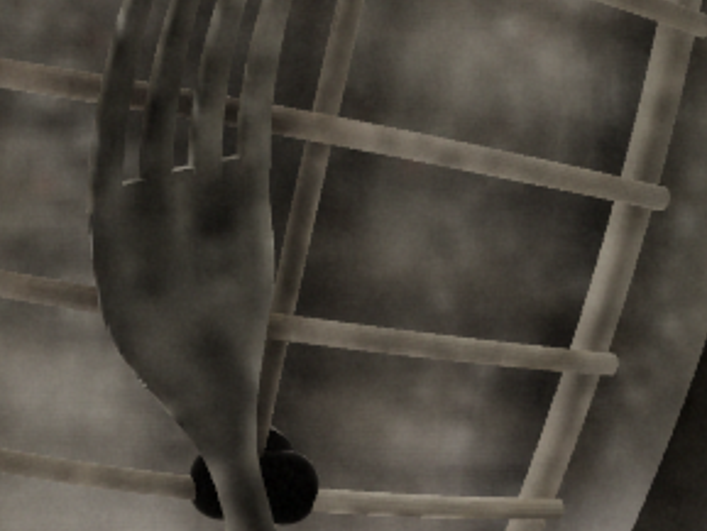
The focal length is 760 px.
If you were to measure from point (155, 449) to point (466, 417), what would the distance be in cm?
5.5

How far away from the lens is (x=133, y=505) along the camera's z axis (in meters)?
0.130

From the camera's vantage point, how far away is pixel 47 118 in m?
0.107

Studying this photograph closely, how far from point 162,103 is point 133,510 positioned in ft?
0.279

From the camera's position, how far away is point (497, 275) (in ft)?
0.410

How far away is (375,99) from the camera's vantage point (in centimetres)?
11.5

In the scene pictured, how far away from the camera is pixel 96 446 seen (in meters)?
0.125

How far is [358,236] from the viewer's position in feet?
0.398

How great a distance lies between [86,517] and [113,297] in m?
0.073

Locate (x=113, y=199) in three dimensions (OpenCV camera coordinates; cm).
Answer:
(-2.4, -0.6, 7.4)

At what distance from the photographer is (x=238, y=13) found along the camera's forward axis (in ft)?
0.248

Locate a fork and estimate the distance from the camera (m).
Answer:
(177,294), 0.082 m

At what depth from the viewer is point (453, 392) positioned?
0.131 m

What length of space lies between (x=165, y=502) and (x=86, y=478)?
1.30 inches

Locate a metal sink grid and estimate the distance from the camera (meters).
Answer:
[282,473], 0.107 meters

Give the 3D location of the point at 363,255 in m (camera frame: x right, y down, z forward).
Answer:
(0.002, -0.002, 0.122)
